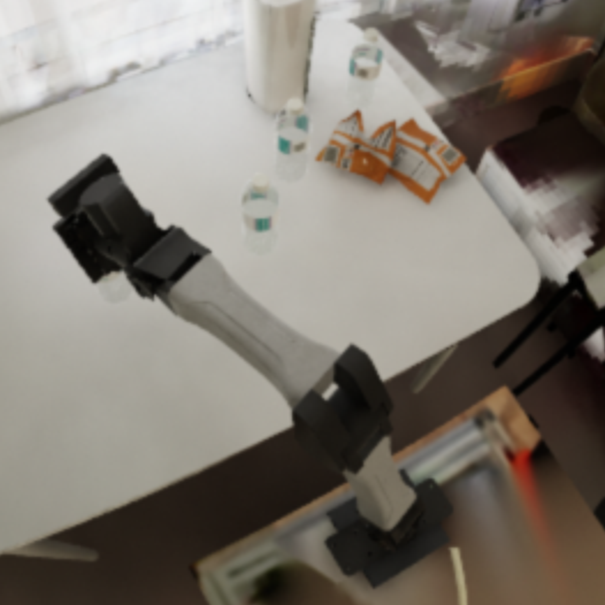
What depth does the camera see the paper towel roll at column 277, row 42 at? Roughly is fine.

The paper towel roll at column 277, row 42 sits about 1.1m away.

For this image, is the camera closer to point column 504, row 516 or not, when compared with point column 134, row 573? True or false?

True

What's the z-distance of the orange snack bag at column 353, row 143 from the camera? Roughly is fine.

The orange snack bag at column 353, row 143 sits about 1.2m away.

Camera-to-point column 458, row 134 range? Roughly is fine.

2.3m or so.

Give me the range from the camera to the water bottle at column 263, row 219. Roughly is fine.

Maybe 1.0m.

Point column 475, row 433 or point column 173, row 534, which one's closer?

I'd say point column 475, row 433.

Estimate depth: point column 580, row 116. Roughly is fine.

Roughly 1.8m.

